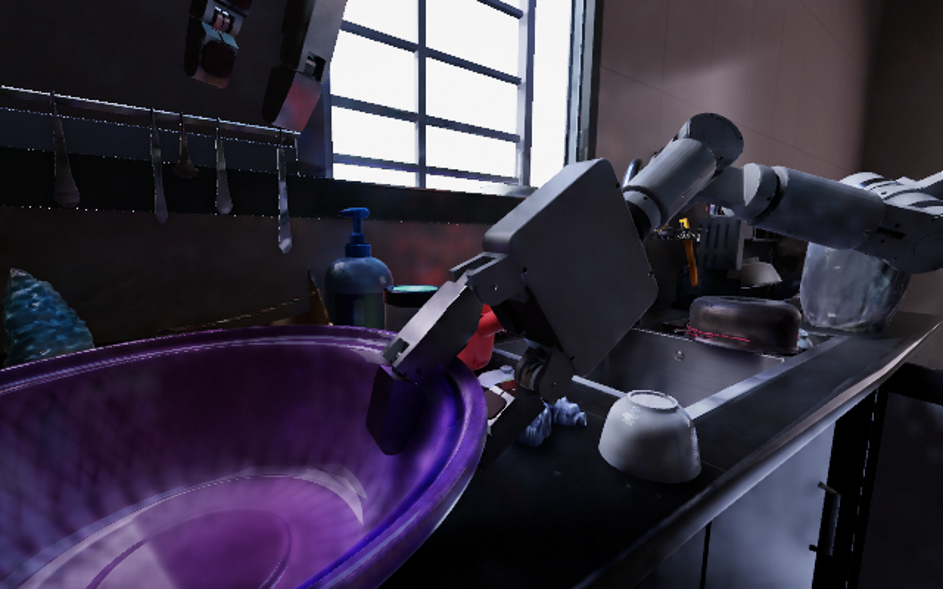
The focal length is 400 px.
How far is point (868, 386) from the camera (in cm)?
67.4
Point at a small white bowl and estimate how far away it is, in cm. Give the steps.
Location: (640, 436)
Edges: (644, 479), (665, 394)
Size in pixels = √((665 − 644)² + (479 − 394)²) = 88 px
True size ≈ 9.2 cm
Distance from the camera = focal length × true size ÷ size in pixels = 400 × 9.2 ÷ 88 = 41.8 cm
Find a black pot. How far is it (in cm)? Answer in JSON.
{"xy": [763, 320], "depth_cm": 81.7}
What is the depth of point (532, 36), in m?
1.221
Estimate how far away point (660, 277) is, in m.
1.326
